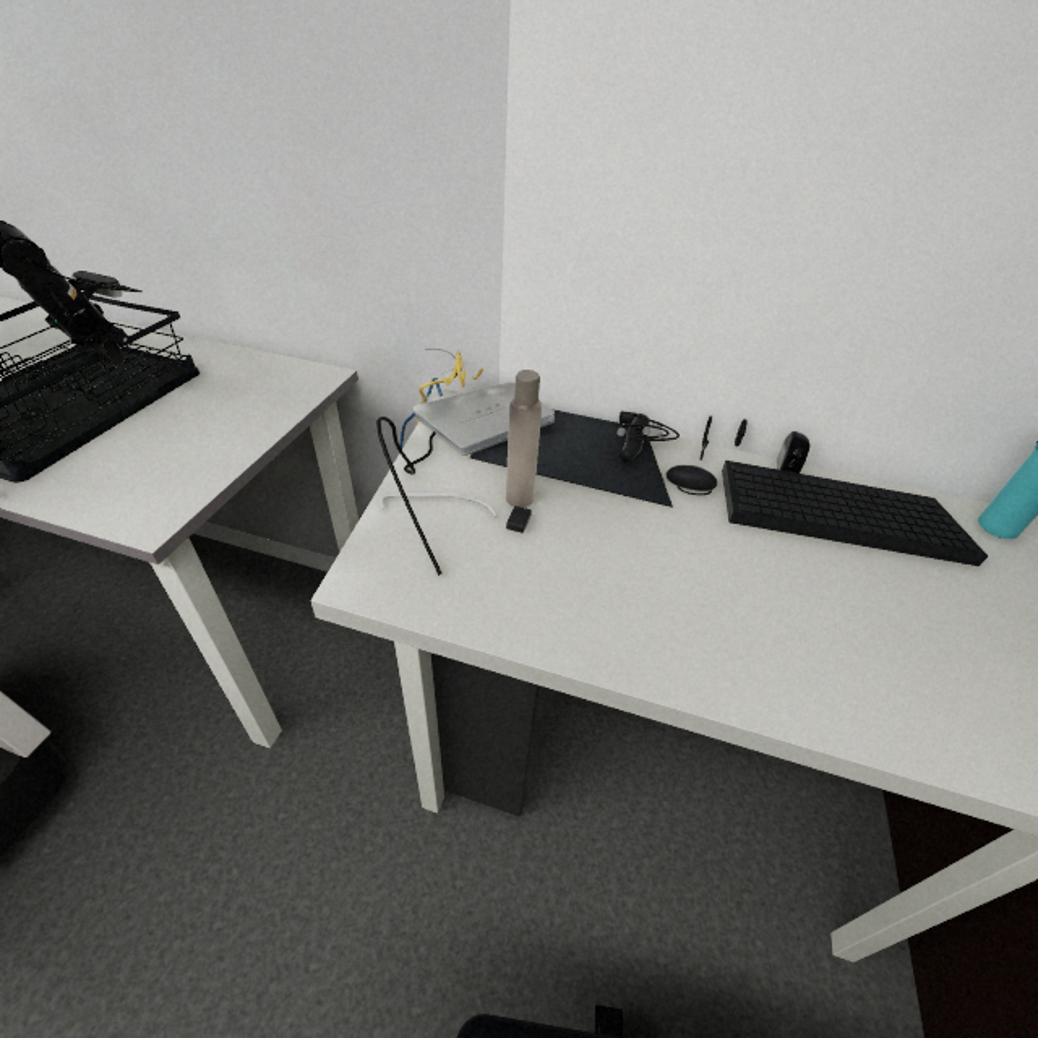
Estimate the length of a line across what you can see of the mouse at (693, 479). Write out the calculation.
Physical size ≈ 8.5 cm
Endpoints: (666, 476), (716, 483)
Size in the image = √((716 - 666)² + (483 - 476)²) = 50 px
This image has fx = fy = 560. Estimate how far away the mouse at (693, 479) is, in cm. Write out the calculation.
Distance from the camera = focal length · physical size / size in the image = 560 · 8.5 / 50 = 95.2 cm
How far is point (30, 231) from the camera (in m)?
1.28
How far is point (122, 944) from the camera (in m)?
1.08
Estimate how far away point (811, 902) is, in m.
1.19
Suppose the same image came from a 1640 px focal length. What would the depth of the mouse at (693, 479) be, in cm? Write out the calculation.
Distance from the camera = focal length · physical size / size in the image = 1640 · 8.5 / 50 = 278.8 cm
